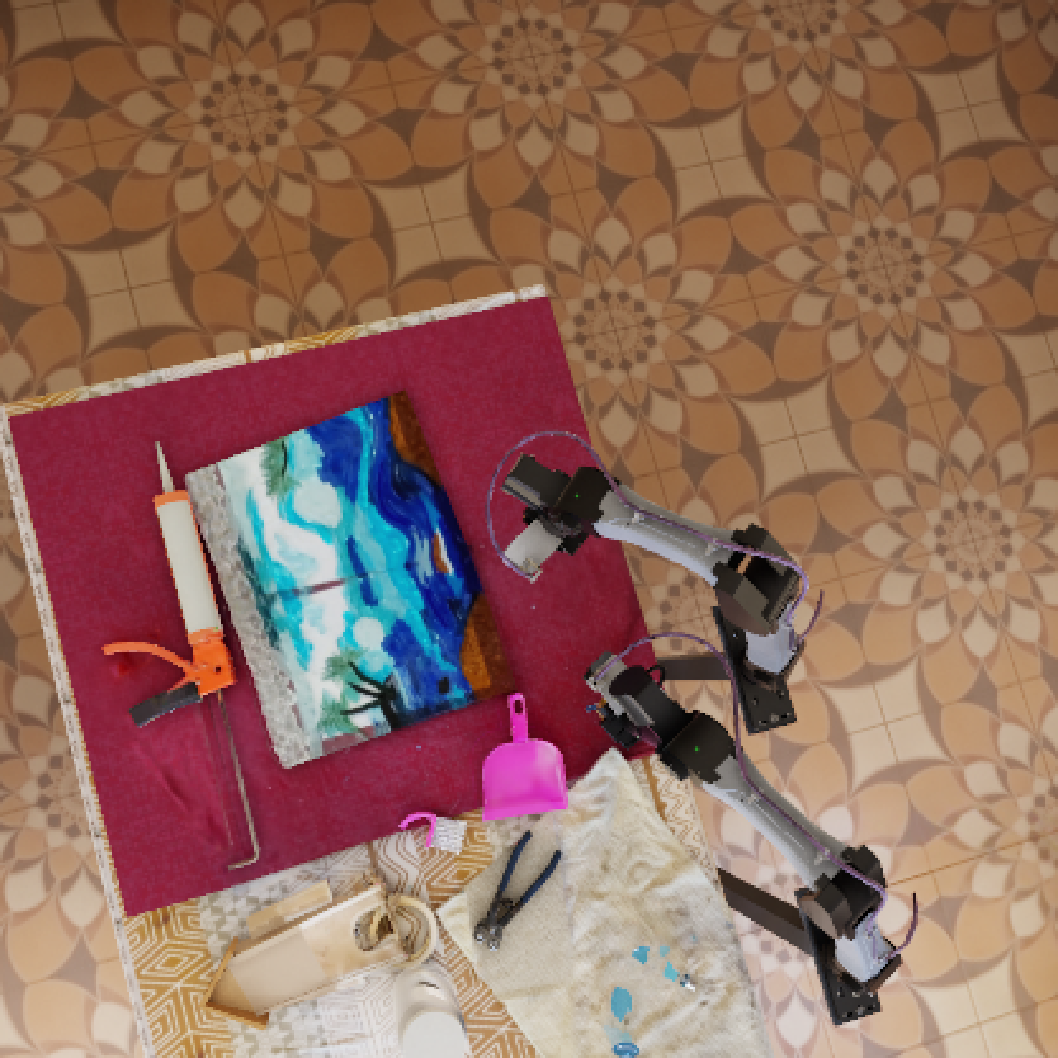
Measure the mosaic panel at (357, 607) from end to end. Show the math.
Actual size ≈ 48.3 cm
Edge pixels: (297, 431), (399, 728)
Size in the image = √((399 − 297)² + (728 − 431)²) = 314 px
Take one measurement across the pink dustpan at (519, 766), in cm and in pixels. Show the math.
Actual size ≈ 18.0 cm
Edge pixels: (510, 699), (526, 813)
Size in the image = √((526 − 510)² + (813 − 699)²) = 115 px
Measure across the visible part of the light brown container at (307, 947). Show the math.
Actual size ≈ 29.5 cm
Edge pixels: (200, 1000), (396, 905)
Size in the image = √((396 − 200)² + (1000 − 905)²) = 218 px
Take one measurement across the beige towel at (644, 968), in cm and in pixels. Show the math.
Actual size ≈ 36.5 cm
Edge pixels: (535, 1050), (728, 906)
Size in the image = √((728 − 535)² + (1050 − 906)²) = 241 px
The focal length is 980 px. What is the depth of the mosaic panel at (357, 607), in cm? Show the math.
Distance from the camera = focal length × actual size ÷ size in the image = 980 × 48.3 ÷ 314 = 150.7 cm
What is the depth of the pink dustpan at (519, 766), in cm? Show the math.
Distance from the camera = focal length × actual size ÷ size in the image = 980 × 18.0 ÷ 115 = 153.4 cm
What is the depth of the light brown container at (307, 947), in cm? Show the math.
Distance from the camera = focal length × actual size ÷ size in the image = 980 × 29.5 ÷ 218 = 132.6 cm
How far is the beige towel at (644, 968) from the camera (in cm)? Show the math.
Distance from the camera = focal length × actual size ÷ size in the image = 980 × 36.5 ÷ 241 = 148.4 cm
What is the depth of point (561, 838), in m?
1.494
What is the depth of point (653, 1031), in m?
1.477
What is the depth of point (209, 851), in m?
1.442
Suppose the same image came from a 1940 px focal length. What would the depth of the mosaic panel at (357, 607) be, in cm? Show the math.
Distance from the camera = focal length × actual size ÷ size in the image = 1940 × 48.3 ÷ 314 = 298.4 cm
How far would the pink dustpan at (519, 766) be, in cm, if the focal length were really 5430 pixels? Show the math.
Distance from the camera = focal length × actual size ÷ size in the image = 5430 × 18.0 ÷ 115 = 849.9 cm
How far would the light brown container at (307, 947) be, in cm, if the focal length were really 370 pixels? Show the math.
Distance from the camera = focal length × actual size ÷ size in the image = 370 × 29.5 ÷ 218 = 50.1 cm
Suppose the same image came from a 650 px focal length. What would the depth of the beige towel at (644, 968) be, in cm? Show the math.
Distance from the camera = focal length × actual size ÷ size in the image = 650 × 36.5 ÷ 241 = 98.4 cm
